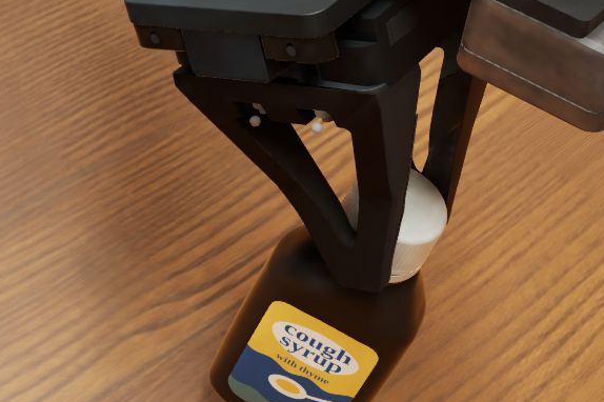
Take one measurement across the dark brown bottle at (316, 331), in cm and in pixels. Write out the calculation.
Actual span: about 5.0 cm
Edge pixels: (248, 293), (392, 373)
Apparent span = sqrt((392 - 248)^2 + (373 - 293)^2) = 165 px
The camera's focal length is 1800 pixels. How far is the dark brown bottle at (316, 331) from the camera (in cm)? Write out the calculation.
Depth = focal length * actual span / apparent span = 1800 * 5.0 / 165 = 54.5 cm
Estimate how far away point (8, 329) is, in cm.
61.3
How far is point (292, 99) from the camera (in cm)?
46.8
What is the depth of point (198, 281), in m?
0.649
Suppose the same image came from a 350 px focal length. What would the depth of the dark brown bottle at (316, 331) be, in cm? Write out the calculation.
Depth = focal length * actual span / apparent span = 350 * 5.0 / 165 = 10.6 cm
